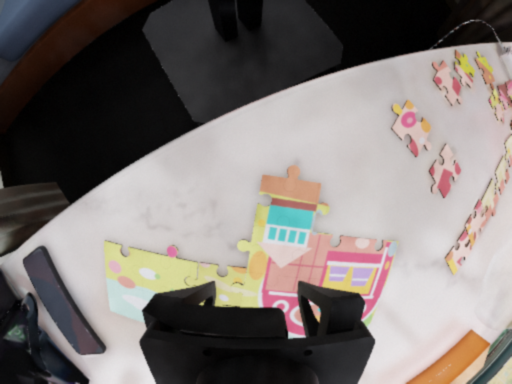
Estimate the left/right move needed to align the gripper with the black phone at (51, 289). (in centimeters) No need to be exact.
29 cm to the left.

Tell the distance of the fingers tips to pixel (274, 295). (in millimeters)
43 mm.

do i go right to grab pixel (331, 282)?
Yep.

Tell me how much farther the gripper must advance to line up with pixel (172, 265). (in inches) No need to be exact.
1 in.

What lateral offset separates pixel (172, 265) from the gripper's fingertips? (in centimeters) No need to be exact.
8 cm to the left.

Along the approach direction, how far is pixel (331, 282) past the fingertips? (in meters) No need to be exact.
0.03 m.

